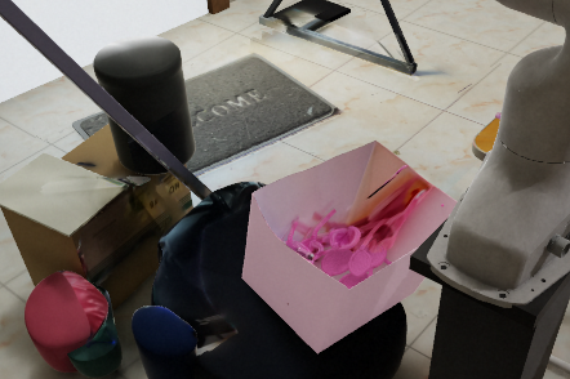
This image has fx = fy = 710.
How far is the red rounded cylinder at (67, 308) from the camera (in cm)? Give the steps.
Real size: about 16.6 cm
Endpoints: (40, 355), (85, 279)
Size in the image = sqrt((85 - 40)^2 + (355 - 279)^2) = 88 px
Depth = focal length * real size / size in the image = 710 * 16.6 / 88 = 133.9 cm
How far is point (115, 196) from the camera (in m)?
1.388
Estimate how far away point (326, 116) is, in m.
2.007
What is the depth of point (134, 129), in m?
1.281
